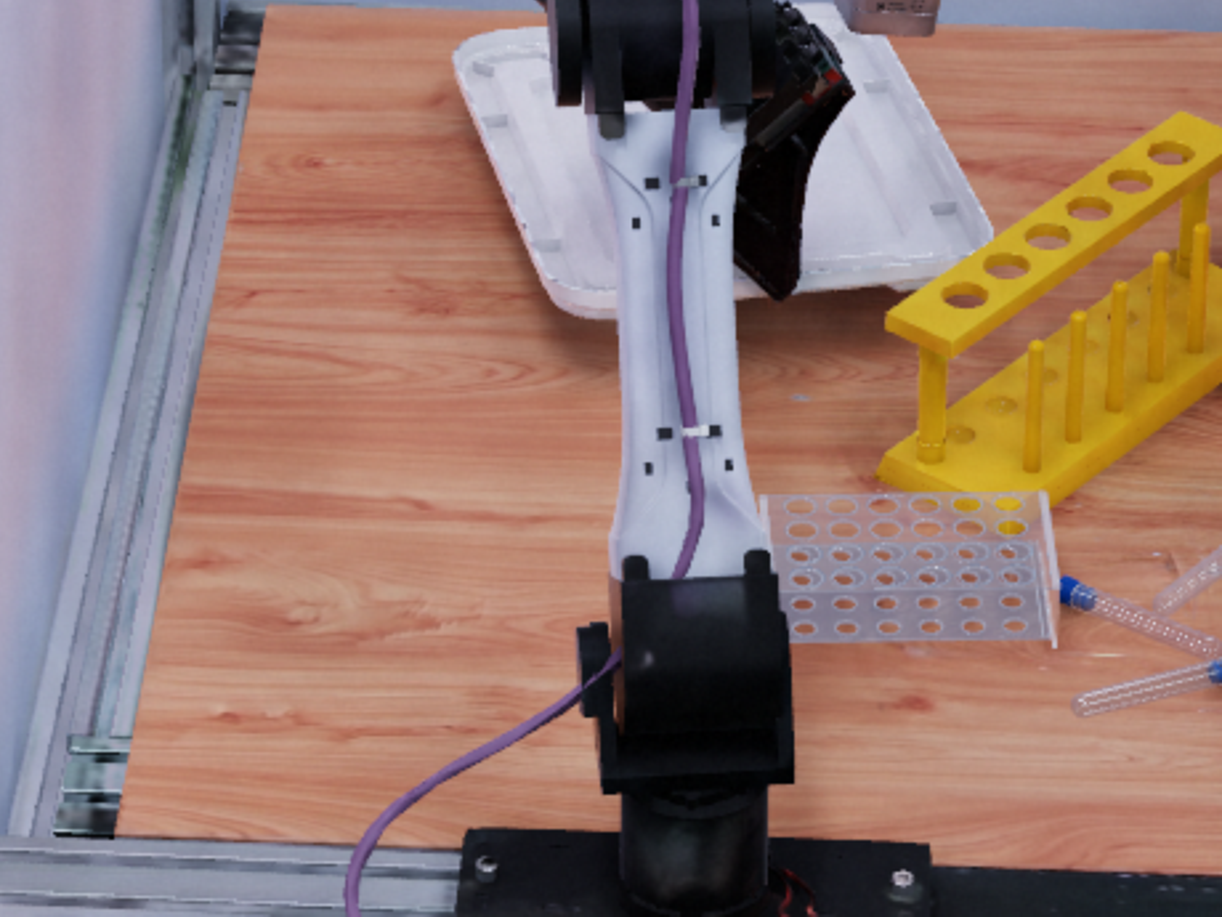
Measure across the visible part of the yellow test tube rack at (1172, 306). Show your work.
Real size: about 19.5 cm
Edges: (874, 475), (1208, 245)
Size in pixels = sqrt((1208 - 874)^2 + (475 - 245)^2) = 406 px
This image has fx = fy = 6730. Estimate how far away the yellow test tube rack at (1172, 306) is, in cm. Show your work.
Distance = focal length * real size / size in pixels = 6730 * 19.5 / 406 = 323.2 cm
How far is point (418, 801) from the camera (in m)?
2.949
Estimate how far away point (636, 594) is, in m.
2.787
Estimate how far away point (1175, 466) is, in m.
3.151
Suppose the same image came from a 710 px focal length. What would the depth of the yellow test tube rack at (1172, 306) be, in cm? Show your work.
Distance = focal length * real size / size in pixels = 710 * 19.5 / 406 = 34.1 cm
